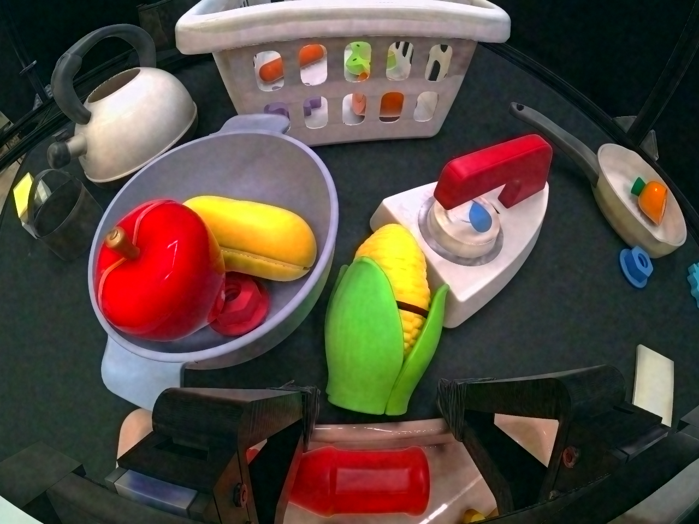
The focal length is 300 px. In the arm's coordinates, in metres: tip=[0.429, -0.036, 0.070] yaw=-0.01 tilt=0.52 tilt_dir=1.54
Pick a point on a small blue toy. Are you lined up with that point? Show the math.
Small blue toy: at (634, 273)
Going straight down, the gripper lands at: (377, 394)
Offset right in the image ~ 0.198 m
Offset up in the image ~ 0.057 m
Image right, in the arm's axes = (cos(yaw), sin(yaw)) = (cos(-0.01), sin(-0.01)) = (1.000, -0.010)
Image up, in the arm's axes = (-sin(yaw), cos(yaw)) = (0.010, 1.000)
Move = offset right * image right + offset up * image up = 0.198 * (1.000, -0.010) + 0.057 * (0.010, 1.000) = (0.199, 0.055) m
New position = tip + move = (0.429, -0.036) + (0.199, 0.055) = (0.628, 0.019) m
Distance to move = sqrt(0.199**2 + 0.055**2) = 0.206 m
Lined up (within 0.02 m)? 0.206 >= 0.02, so no
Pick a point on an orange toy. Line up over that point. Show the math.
Orange toy: at (647, 200)
Going straight down, the gripper lands at: (377, 394)
Offset right in the image ~ 0.259 m
Offset up in the image ~ 0.125 m
Image right, in the arm's axes = (cos(yaw), sin(yaw)) = (cos(-0.01), sin(-0.01)) = (1.000, -0.010)
Image up, in the arm's axes = (-sin(yaw), cos(yaw)) = (0.010, 1.000)
Move = offset right * image right + offset up * image up = 0.259 * (1.000, -0.010) + 0.125 * (0.010, 1.000) = (0.260, 0.122) m
New position = tip + move = (0.429, -0.036) + (0.260, 0.122) = (0.689, 0.086) m
Distance to move = sqrt(0.260**2 + 0.122**2) = 0.287 m
Already lined up (within 0.02 m)? 0.287 >= 0.02, so no
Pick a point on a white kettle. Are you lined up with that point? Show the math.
White kettle: at (144, 100)
Going straight down, the gripper lands at: (377, 394)
Offset right in the image ~ -0.167 m
Offset up in the image ~ 0.179 m
Image right, in the arm's axes = (cos(yaw), sin(yaw)) = (cos(-0.01), sin(-0.01)) = (1.000, -0.010)
Image up, in the arm's axes = (-sin(yaw), cos(yaw)) = (0.010, 1.000)
Move = offset right * image right + offset up * image up = -0.167 * (1.000, -0.010) + 0.179 * (0.010, 1.000) = (-0.165, 0.181) m
New position = tip + move = (0.429, -0.036) + (-0.165, 0.181) = (0.264, 0.145) m
Distance to move = sqrt((-0.165)**2 + 0.181**2) = 0.245 m
Lined up (within 0.02 m)? 0.245 >= 0.02, so no
